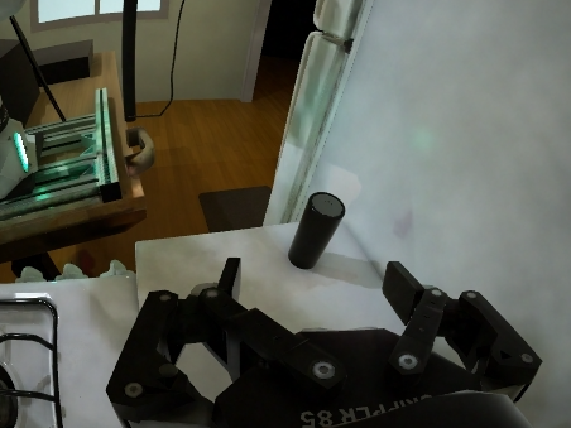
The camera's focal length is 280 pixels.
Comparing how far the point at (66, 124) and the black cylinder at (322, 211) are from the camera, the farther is the point at (66, 124).
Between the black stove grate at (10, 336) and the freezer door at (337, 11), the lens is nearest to the black stove grate.
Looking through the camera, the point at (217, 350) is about 10.4 centimetres away.
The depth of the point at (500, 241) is 19.6 centimetres.
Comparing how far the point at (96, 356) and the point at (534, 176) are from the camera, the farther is the point at (96, 356).
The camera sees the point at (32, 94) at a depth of 58.1 centimetres.
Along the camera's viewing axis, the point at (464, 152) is 21.9 centimetres out.
